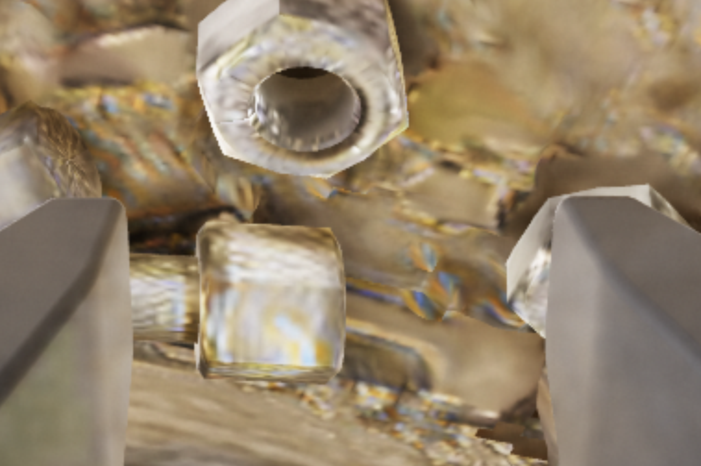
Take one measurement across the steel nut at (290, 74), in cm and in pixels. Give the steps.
Physical size ≈ 1.4 cm
Edges: (201, 94), (399, 50)
Size in the image = √((399 - 201)² + (94 - 50)²) = 203 px
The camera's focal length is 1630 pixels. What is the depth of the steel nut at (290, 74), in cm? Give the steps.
Depth = focal length · physical size / size in the image = 1630 · 1.4 / 203 = 11.2 cm
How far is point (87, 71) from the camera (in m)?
0.125
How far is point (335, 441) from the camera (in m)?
0.154
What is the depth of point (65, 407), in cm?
7.2
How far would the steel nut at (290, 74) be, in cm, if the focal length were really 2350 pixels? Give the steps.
Depth = focal length · physical size / size in the image = 2350 · 1.4 / 203 = 16.2 cm
